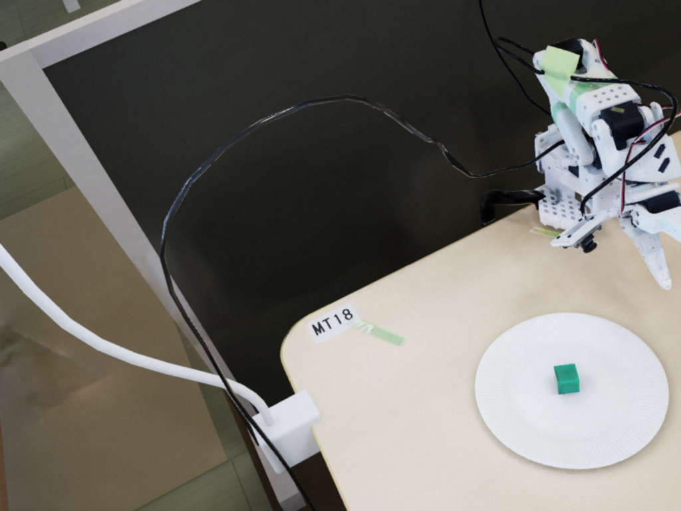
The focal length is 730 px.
Q1. Under 50 cm from the camera, the green cube at (564, 379)? Return a boolean.
A1. False

Q2. How much farther from the viewer is the spot at (2, 466) than the spot at (598, 504)? Tell me briefly.
A2. Something like 114.3 cm.

Q3. Nearer to camera: the spot at (347, 128), or the white dish at (528, 360)? Answer in a sentence.
A3. The white dish at (528, 360) is nearer the lens.

